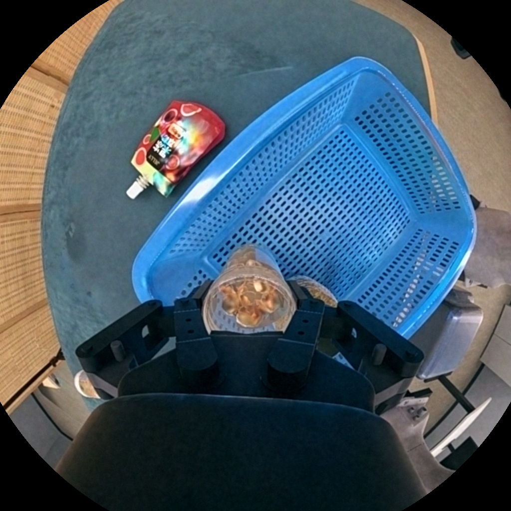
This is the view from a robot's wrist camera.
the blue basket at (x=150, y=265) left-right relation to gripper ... left
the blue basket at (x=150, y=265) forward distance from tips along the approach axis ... 1.0 cm
